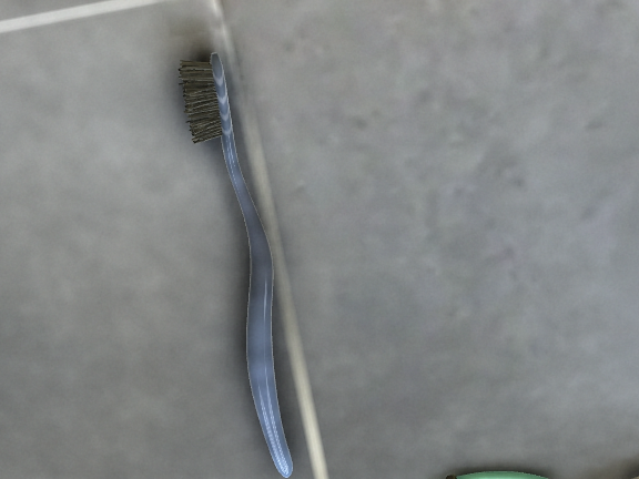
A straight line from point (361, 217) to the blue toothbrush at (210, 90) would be 81mm long.
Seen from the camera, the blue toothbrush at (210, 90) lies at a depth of 359mm.
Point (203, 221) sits 388mm from the camera.
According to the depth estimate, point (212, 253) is 393mm from the camera.
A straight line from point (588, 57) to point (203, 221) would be 164mm long.
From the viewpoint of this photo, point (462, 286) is 404mm away.
